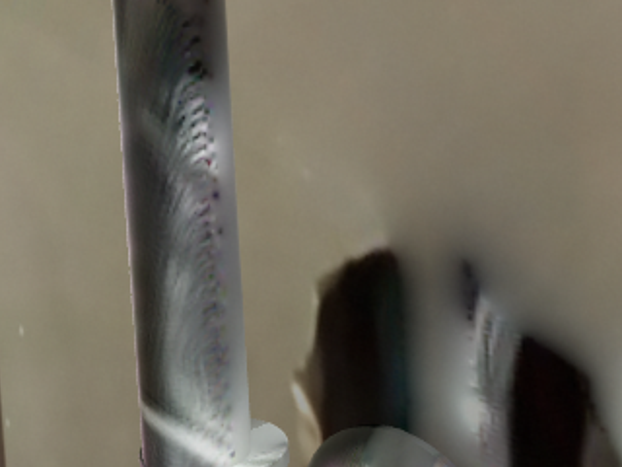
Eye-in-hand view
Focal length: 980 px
Tell me how far into the scene the spot at column 208, row 41 sits, measured from the camera. (in inches) Round it. Tell me briefly.
In camera coordinates, the spot at column 208, row 41 has a depth of 5 inches.
Tell me how far into the scene the spot at column 181, row 419 sits, measured from the camera. (in inches) Round it. Tell me briefly.
In camera coordinates, the spot at column 181, row 419 has a depth of 5 inches.
Tell me how far into the scene the spot at column 232, row 308 sits, measured from the camera. (in inches) Round it. Tell me briefly.
In camera coordinates, the spot at column 232, row 308 has a depth of 5 inches.
Tell me how far into the scene the spot at column 220, row 444 sits, measured from the camera. (in inches) Round it. Tell me briefly.
In camera coordinates, the spot at column 220, row 444 has a depth of 6 inches.
